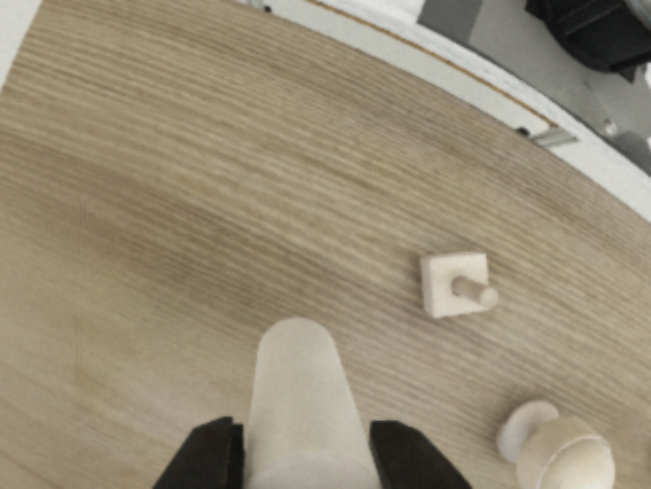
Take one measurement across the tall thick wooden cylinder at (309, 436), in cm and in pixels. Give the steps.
Physical size ≈ 2.7 cm
Endpoints: (247, 436), (365, 436)
Size in the image = 365 - 247 = 118 px
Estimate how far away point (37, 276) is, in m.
0.238
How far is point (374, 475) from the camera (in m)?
0.085
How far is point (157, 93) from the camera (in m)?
0.221
